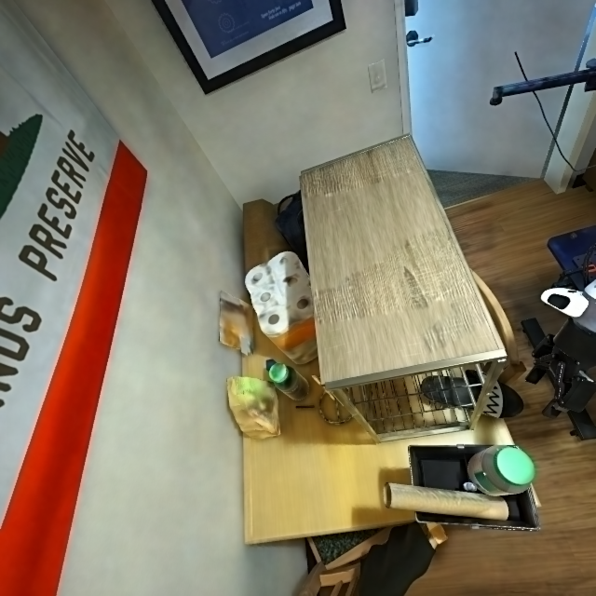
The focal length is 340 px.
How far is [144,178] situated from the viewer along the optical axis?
1117mm

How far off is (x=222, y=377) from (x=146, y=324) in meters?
0.415

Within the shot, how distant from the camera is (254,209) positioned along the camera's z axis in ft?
5.958

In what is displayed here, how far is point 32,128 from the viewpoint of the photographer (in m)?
0.744

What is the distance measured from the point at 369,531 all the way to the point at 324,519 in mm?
312

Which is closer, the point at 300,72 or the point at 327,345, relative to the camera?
the point at 327,345

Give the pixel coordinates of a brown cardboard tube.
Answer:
(489, 504)

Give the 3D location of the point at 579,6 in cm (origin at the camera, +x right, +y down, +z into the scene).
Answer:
(127.4, -131.7, 152.1)

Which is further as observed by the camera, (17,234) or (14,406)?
(17,234)

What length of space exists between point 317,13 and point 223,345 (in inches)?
52.41

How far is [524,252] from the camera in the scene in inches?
80.74

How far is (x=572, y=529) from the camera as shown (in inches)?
54.50

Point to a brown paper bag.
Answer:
[258, 413]

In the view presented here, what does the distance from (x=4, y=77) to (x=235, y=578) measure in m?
1.409

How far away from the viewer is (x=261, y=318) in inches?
45.57

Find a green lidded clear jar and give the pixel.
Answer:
(497, 486)

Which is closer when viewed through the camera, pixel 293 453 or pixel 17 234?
pixel 17 234

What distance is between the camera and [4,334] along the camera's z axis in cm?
57.2

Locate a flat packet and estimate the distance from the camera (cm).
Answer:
[232,313], 143.2 cm

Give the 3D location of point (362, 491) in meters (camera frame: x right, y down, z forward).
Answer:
(0.202, 0.603, 1.049)

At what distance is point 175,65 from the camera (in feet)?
4.554

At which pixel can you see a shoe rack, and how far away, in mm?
[378, 204], 789 mm
